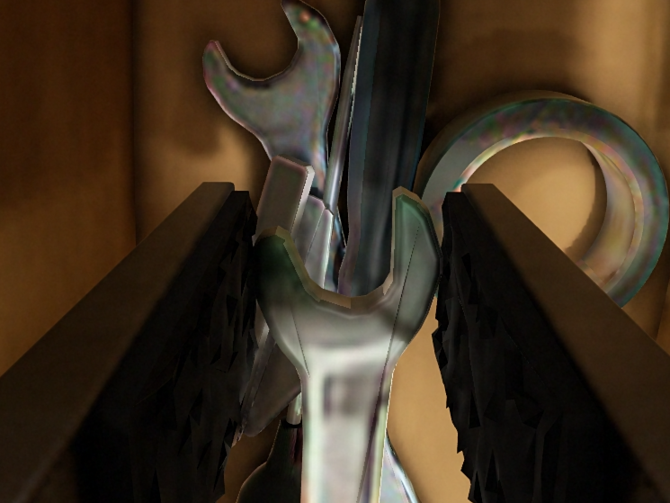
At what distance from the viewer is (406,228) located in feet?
0.272

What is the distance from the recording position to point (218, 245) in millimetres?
67

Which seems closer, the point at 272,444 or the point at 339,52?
the point at 339,52

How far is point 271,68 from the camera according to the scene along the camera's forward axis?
151mm

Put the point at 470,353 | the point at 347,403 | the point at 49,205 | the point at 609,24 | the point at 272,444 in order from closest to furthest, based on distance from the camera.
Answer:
the point at 470,353 → the point at 347,403 → the point at 49,205 → the point at 609,24 → the point at 272,444

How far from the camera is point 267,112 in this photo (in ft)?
0.488

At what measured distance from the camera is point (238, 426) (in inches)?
6.66

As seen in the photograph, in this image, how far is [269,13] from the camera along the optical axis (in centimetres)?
14.7

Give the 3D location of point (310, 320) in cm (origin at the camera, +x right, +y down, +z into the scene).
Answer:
(-0.3, 0.8, 8.7)

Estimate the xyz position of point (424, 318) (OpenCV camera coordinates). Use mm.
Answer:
(11, 8, 87)

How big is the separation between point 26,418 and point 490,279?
0.037 meters

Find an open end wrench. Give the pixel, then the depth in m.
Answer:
(300, 134), 0.150 m

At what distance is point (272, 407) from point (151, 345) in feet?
0.403

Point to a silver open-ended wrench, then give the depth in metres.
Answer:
[326, 330], 0.087 metres

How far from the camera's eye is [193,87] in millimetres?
152

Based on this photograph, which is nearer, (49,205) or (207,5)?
(49,205)

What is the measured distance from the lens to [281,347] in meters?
0.088

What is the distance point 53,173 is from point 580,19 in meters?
0.108

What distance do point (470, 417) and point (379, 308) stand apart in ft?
0.079
